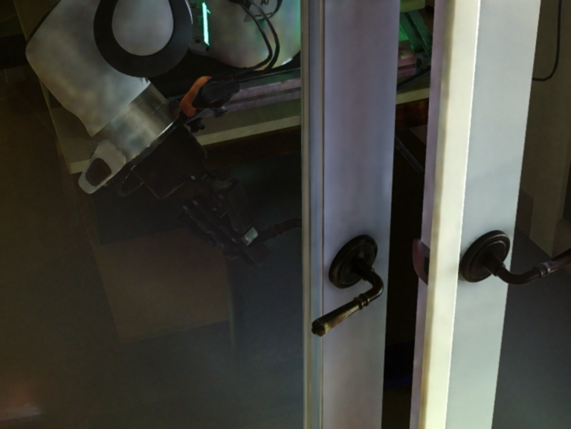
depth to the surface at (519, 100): 1.7 metres
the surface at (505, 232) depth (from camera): 1.8 metres
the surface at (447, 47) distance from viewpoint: 1.6 metres
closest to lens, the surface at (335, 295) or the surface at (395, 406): the surface at (335, 295)
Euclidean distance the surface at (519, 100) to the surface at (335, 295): 0.3 metres
